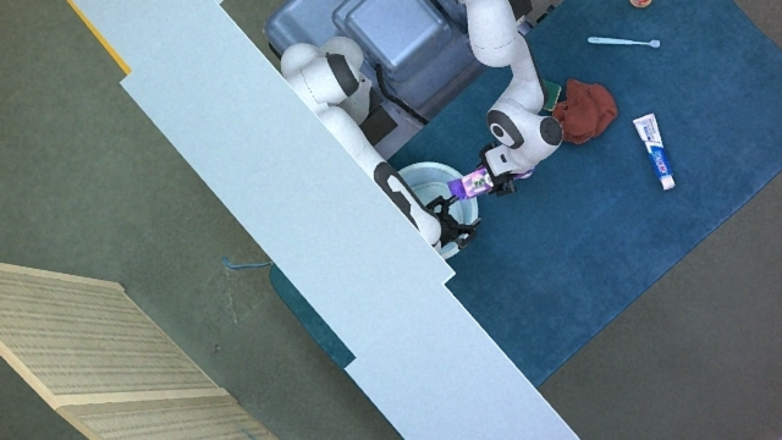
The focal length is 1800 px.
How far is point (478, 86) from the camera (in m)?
4.71
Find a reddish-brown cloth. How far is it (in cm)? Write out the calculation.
Location: (584, 120)
Edges: (569, 141), (599, 84)
Size in the image = sqrt((599 - 569)^2 + (141 - 84)^2) = 64 px
Real size: about 16.9 cm
Depth = focal length * real size / size in the image = 1800 * 16.9 / 64 = 475.3 cm
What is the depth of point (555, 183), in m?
4.66
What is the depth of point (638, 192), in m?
4.63
